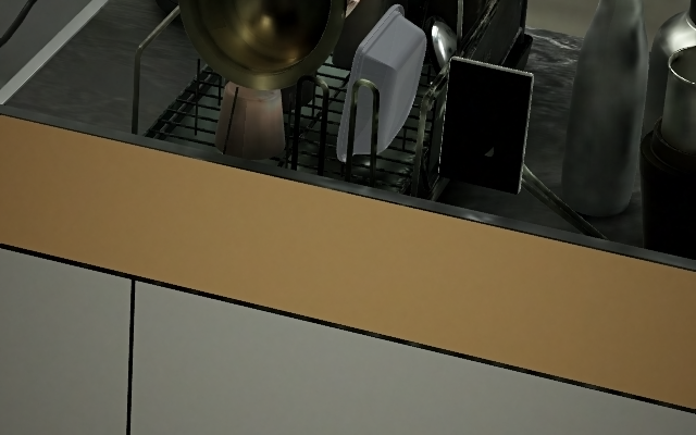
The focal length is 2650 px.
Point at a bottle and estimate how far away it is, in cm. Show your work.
Pixel: (592, 150)
Edges: (570, 102), (643, 111)
Size in pixels = sqrt((643 - 570)^2 + (111 - 102)^2) = 74 px
Physical size: about 6.9 cm
Distance from the camera = focal length * physical size / size in pixels = 2650 * 6.9 / 74 = 247.1 cm
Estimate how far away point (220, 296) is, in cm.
245.2
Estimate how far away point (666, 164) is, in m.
2.41
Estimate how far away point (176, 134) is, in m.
2.60
